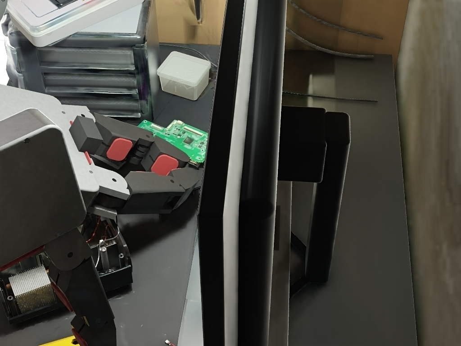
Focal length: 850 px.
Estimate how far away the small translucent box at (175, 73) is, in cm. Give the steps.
Physical size ≈ 8.3 cm
Endpoints: (158, 68), (208, 82)
Size in the image = √((208 − 158)² + (82 − 68)²) = 52 px
Distance from the camera = focal length × physical size / size in the image = 850 × 8.3 / 52 = 135.7 cm
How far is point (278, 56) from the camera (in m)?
0.79
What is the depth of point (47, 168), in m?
0.75
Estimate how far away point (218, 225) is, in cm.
47.6
